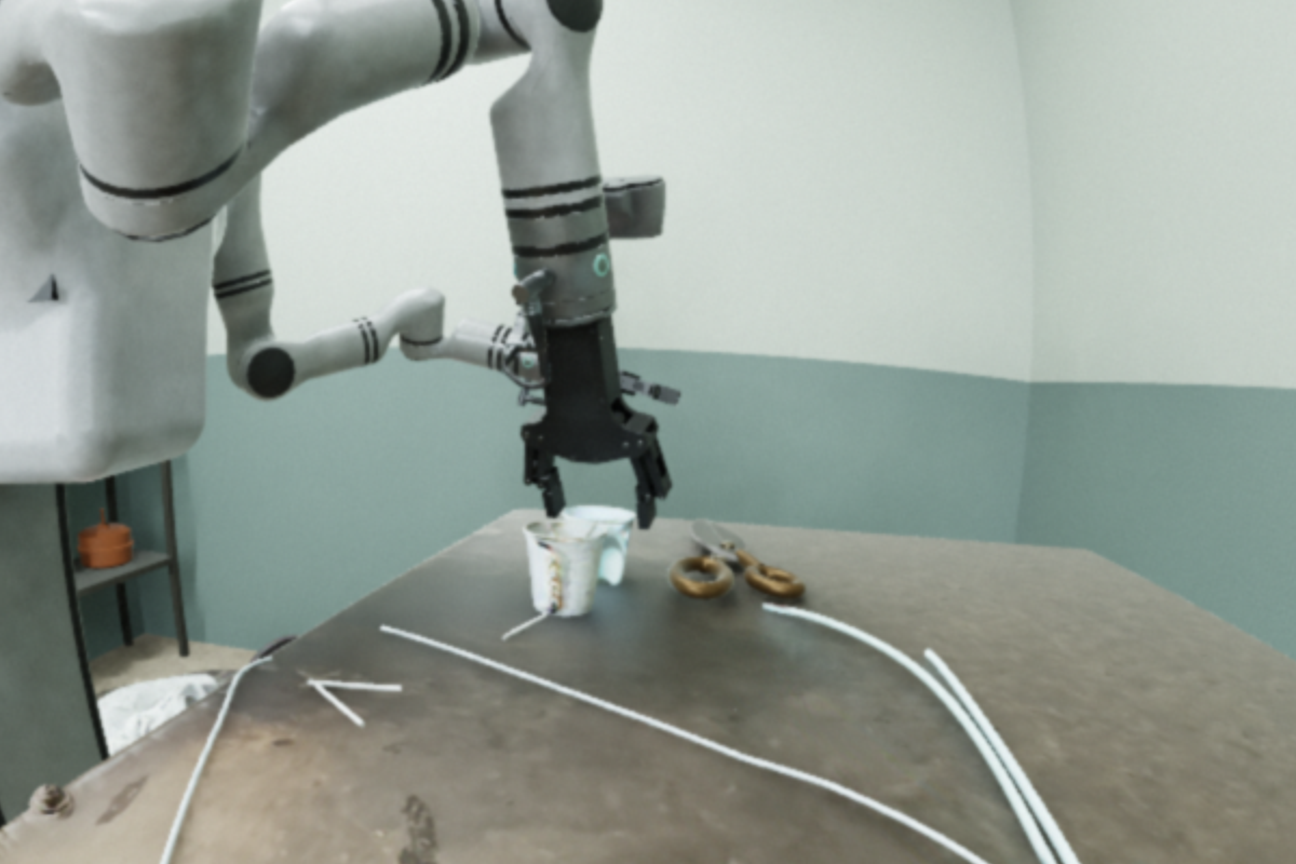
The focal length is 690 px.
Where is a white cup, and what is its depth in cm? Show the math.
Location: (562, 588)
Endpoints: (529, 568), (598, 568)
Size in pixels = 598 - 529 = 69 px
Real size ≈ 4.1 cm
Depth = focal length · real size / size in pixels = 690 · 4.1 / 69 = 41.0 cm
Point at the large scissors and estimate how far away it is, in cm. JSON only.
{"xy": [754, 577], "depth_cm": 46.4}
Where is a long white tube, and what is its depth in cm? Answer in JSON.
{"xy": [1029, 824], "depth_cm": 18.5}
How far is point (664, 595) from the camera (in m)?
0.462
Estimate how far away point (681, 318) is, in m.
1.882
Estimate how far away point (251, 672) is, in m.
0.303
